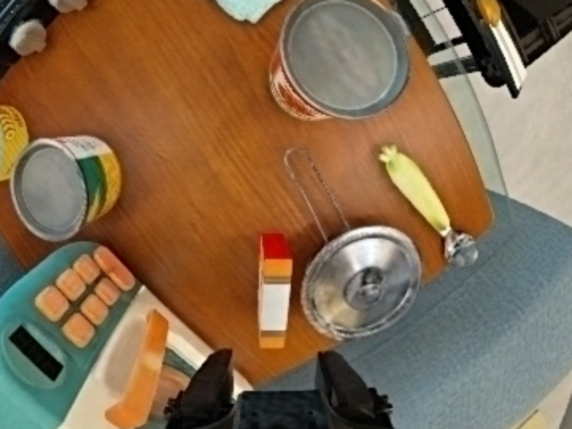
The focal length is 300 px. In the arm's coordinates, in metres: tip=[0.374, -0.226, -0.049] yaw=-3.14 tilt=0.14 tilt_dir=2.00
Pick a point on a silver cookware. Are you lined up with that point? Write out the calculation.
Silver cookware: at (359, 262)
Where the gripper would land: (269, 322)
Gap right in the picture: about 0.066 m
Gap up in the picture: about 0.034 m
Picture right, in the arm's axes = (cos(yaw), sin(yaw)) = (cos(-3.14), sin(-3.14)) = (-1.000, -0.002)
Picture up, in the arm's axes = (-sin(yaw), cos(yaw)) = (0.002, -1.000)
Move = gap right * picture right + gap up * picture up = 0.066 * (-1.000, -0.002) + 0.034 * (0.002, -1.000) = (-0.066, -0.034) m
Target = tip + move = (0.374, -0.226) + (-0.066, -0.034) = (0.308, -0.260) m
Length of the move = sqrt((-0.066)^2 + (-0.034)^2) = 0.074 m
Lined up (within 0.02 m)? 0.074 >= 0.02, so no
